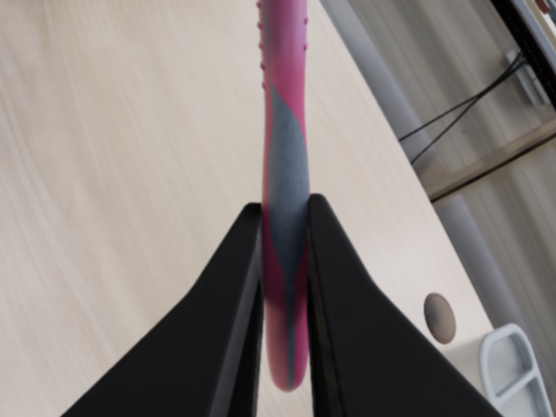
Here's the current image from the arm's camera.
sideways move to the cable grommet (metres; use signs: + is right) = 0.14
jaw tips to the cable grommet forward along the approach axis (metres) = 0.17
